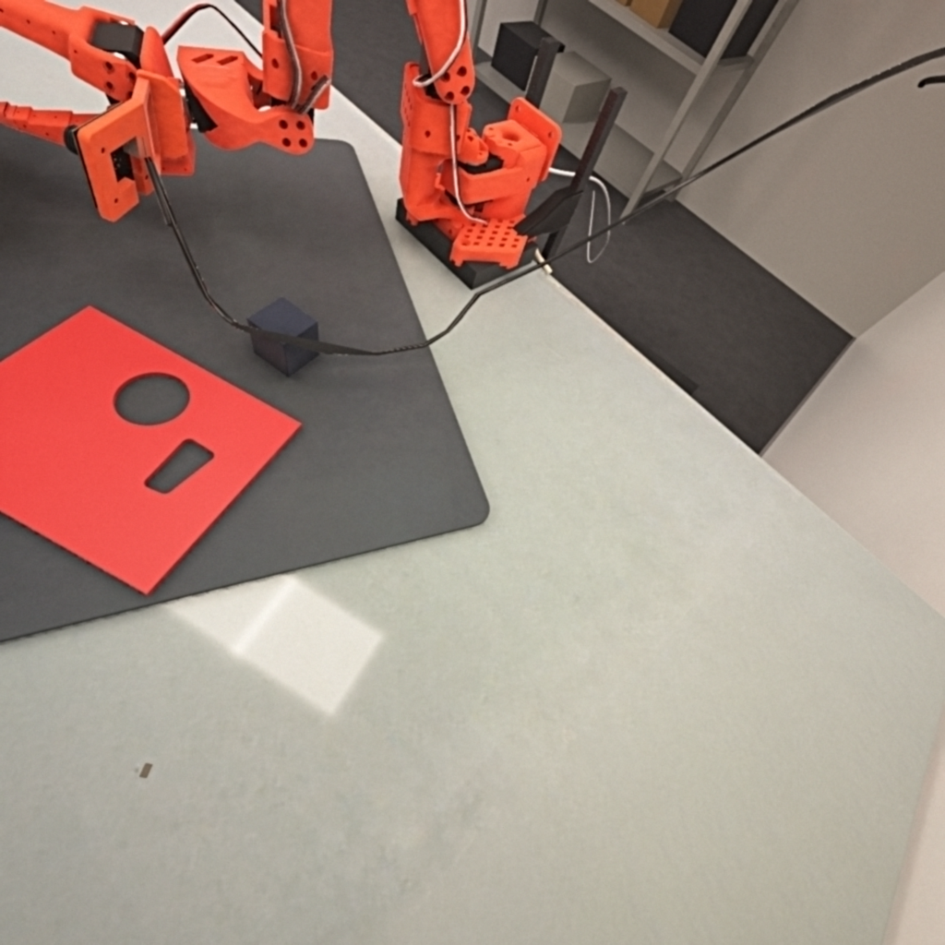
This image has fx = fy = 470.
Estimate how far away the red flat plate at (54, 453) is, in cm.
26.0
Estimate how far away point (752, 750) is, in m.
0.26
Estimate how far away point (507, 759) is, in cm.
23.0
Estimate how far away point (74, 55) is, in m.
0.24
